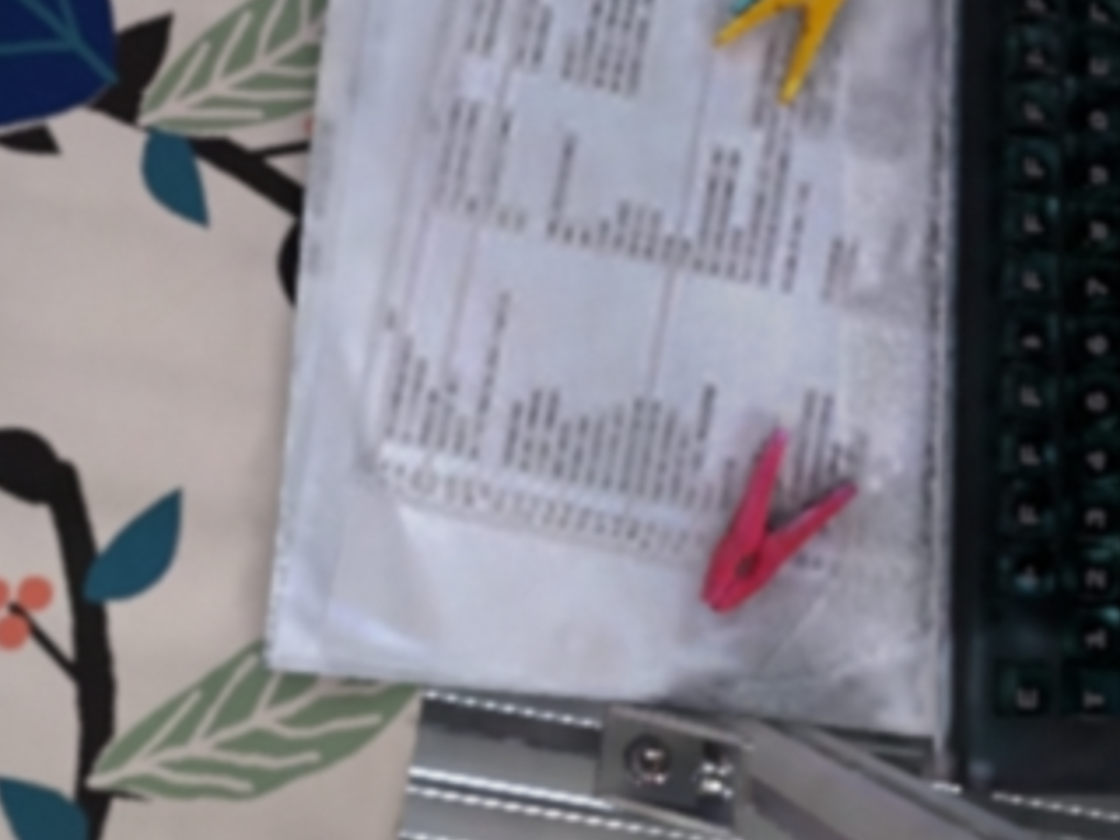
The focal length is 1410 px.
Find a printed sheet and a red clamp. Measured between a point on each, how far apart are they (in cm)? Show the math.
Printed sheet: pixel (708, 302), depth ≈ 42.9 cm
Red clamp: pixel (803, 526), depth ≈ 41.7 cm
Difference in the image plane ≈ 7.1 cm
Depth difference = 42.9 − 41.7 = 1.2 cm
Distance = √(difference in the image plane² + depth difference²) = √(7.1² + 1.2²) = 7.2 cm
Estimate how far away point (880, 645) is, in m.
0.424
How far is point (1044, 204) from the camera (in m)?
0.431
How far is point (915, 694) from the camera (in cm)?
42.5
